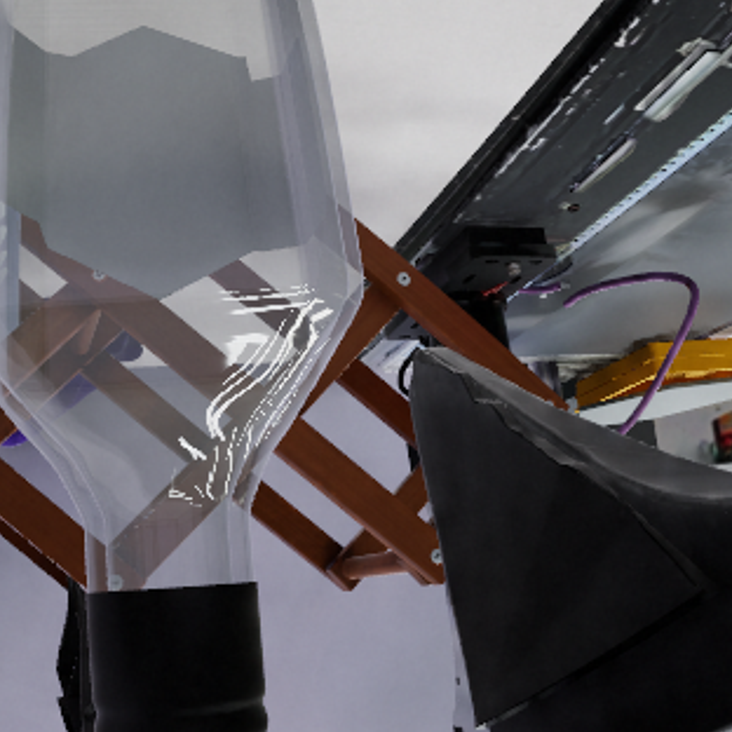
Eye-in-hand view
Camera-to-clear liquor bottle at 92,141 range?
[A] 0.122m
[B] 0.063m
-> A
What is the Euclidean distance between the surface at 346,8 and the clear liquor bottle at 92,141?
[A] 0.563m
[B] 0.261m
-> B
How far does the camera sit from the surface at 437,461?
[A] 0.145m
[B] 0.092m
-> A
